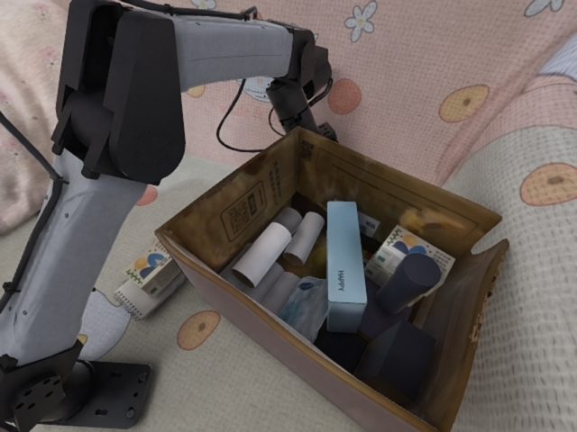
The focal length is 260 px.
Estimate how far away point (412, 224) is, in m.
0.357
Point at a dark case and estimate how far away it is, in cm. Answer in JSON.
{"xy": [386, 360], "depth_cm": 23.9}
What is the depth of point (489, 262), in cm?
25.3
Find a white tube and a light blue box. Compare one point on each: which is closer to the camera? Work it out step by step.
White tube: at (294, 248), depth ≈ 42.1 cm
Light blue box: at (345, 283), depth ≈ 29.2 cm
Comparison: 29.2 < 42.1
Closer: light blue box
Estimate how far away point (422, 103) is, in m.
0.473
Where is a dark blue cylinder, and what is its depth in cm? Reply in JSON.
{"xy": [423, 267], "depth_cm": 29.6}
